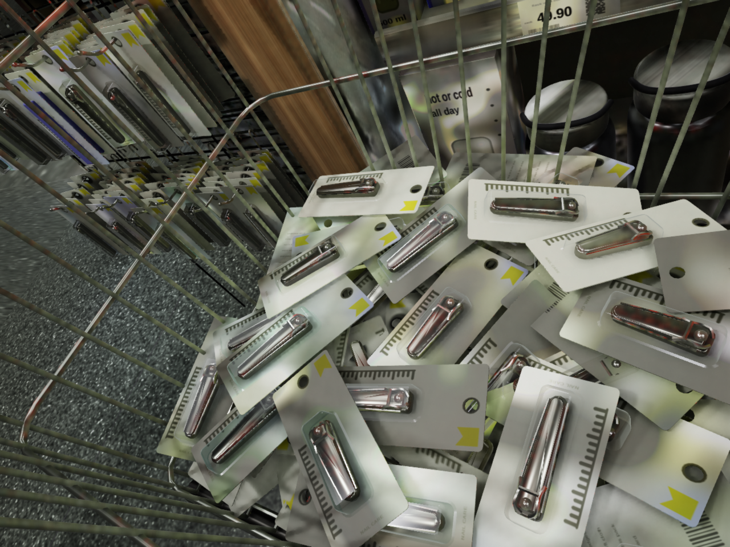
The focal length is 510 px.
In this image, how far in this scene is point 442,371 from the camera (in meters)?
0.319

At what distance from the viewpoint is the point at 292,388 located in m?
0.354

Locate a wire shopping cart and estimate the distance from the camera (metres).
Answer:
[267,529], 0.368 metres

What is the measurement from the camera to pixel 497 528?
26.3cm

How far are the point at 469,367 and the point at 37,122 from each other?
0.575 m

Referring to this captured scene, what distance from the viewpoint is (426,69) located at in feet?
1.813

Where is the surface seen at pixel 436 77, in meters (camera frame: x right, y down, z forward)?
(0.078, -0.214, 0.556)

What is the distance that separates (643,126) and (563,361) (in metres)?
0.343

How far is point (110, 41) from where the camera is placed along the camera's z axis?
449 mm

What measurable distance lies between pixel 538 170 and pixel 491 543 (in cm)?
27.8

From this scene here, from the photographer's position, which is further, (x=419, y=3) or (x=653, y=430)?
(x=419, y=3)

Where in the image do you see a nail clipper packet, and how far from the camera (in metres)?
[155,128], 0.546 metres

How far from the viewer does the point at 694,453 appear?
10.00 inches

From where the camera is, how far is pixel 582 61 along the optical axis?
31.3cm

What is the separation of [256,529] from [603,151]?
512 millimetres

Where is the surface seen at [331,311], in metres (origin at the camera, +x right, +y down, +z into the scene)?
(-0.025, 0.029, 0.378)

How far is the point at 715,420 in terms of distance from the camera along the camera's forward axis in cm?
27.0

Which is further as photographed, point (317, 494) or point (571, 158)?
point (571, 158)

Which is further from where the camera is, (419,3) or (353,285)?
(419,3)
